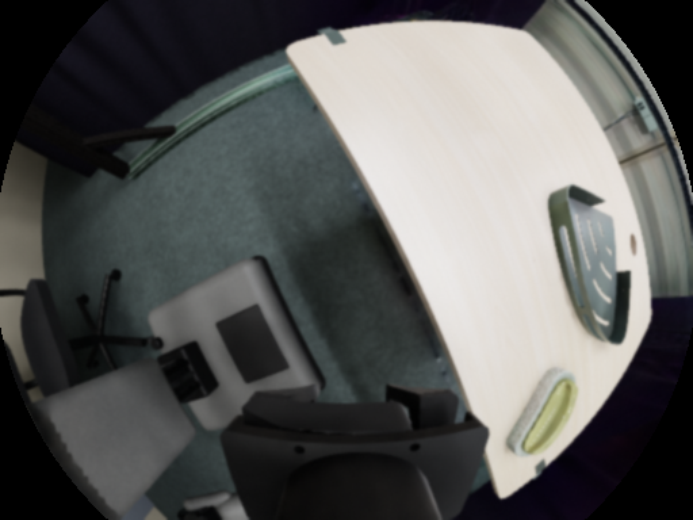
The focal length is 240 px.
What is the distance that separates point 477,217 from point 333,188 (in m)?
0.704

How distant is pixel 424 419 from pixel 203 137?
120.4 cm

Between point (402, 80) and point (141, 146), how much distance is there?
1.342 metres

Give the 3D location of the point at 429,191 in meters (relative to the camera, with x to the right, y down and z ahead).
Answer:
(0.084, -0.069, 0.230)

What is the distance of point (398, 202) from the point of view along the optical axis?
8.95 inches

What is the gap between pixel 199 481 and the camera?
741 mm

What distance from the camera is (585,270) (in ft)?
0.768

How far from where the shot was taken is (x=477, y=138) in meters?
0.238

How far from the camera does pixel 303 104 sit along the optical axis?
2.935 feet

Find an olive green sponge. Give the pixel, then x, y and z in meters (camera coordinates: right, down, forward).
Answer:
[529,429], at (0.234, 0.217, 0.193)

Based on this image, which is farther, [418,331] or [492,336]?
[418,331]

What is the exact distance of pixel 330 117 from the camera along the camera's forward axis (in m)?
0.231

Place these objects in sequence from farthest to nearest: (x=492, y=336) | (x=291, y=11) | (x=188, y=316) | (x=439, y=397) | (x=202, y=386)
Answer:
(x=291, y=11) → (x=188, y=316) → (x=202, y=386) → (x=492, y=336) → (x=439, y=397)

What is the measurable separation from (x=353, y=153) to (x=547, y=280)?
278 millimetres

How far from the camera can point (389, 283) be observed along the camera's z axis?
859mm

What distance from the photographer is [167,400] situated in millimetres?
281

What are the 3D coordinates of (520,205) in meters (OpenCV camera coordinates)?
(0.209, -0.066, 0.235)

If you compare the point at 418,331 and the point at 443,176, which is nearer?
the point at 443,176
